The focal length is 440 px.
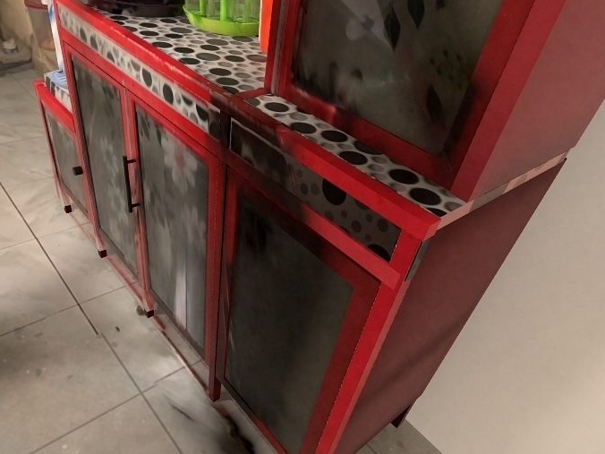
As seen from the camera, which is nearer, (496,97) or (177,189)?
(496,97)

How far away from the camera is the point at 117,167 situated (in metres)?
1.118

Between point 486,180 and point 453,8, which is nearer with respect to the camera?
point 453,8

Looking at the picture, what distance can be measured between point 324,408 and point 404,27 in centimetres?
58.3

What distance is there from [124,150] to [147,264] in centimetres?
31.5

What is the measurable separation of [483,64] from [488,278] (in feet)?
1.635

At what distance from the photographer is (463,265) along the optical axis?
673 mm

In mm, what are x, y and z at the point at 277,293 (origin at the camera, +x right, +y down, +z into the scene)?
(-43, 115, 739)

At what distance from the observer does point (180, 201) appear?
908 mm

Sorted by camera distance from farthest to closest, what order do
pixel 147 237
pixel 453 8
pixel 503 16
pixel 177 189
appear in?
pixel 147 237 → pixel 177 189 → pixel 453 8 → pixel 503 16

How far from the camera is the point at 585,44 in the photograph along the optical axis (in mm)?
503

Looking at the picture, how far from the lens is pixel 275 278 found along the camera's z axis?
0.730 metres

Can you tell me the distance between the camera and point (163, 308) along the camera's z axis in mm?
1195

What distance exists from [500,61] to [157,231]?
825 mm

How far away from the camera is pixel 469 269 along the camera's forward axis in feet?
2.336

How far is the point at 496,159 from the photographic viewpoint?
510 mm

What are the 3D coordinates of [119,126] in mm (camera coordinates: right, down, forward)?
(-431, -232, 1023)
